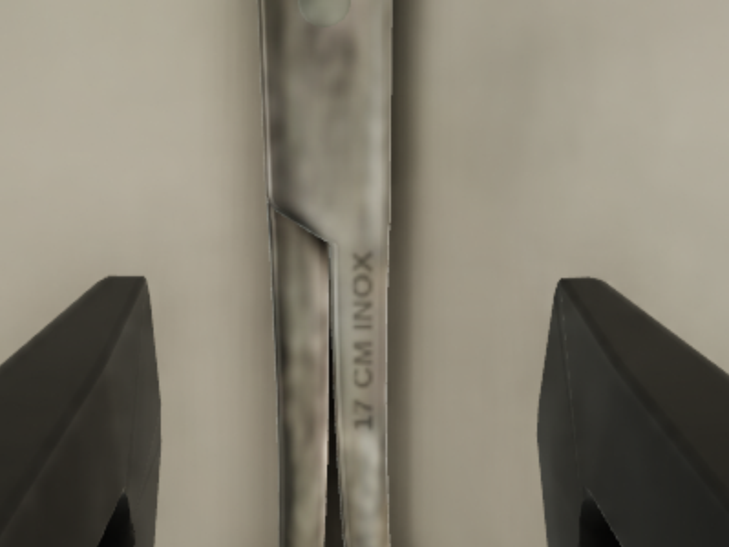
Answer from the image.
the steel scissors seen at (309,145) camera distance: 11.3 cm.
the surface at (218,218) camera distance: 12.2 cm.
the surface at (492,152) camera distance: 12.0 cm.
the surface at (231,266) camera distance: 12.4 cm.
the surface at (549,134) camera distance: 11.9 cm.
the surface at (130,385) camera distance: 7.6 cm.
